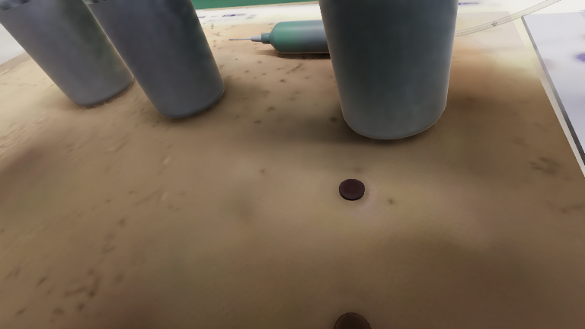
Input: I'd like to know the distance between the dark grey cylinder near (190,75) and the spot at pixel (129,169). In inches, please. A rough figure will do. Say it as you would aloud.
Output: three inches
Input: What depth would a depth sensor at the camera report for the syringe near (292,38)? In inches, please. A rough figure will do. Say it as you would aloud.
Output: nine inches
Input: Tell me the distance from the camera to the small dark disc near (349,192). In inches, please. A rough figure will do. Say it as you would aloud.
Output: five inches
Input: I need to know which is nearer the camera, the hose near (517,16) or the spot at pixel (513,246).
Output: the spot at pixel (513,246)
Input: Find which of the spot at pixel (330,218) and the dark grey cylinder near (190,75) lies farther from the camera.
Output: the dark grey cylinder near (190,75)
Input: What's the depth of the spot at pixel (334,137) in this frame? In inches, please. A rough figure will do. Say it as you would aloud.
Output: seven inches
